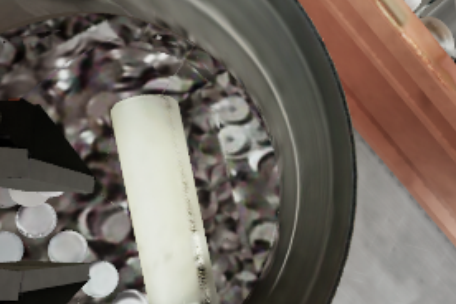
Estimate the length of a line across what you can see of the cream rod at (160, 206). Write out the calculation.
Actual size ≈ 3.3 cm
Opposite edges: (130, 213), (198, 199)
Size in pixels = √((198 - 130)² + (213 - 199)²) = 69 px
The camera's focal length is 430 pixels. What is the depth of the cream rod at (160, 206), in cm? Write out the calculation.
Depth = focal length × actual size / size in pixels = 430 × 3.3 / 69 = 20.6 cm
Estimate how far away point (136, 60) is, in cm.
24.0
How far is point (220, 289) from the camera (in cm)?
24.1
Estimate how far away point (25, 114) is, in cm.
12.2
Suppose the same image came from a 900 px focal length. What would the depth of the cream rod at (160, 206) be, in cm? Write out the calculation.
Depth = focal length × actual size / size in pixels = 900 × 3.3 / 69 = 43.0 cm
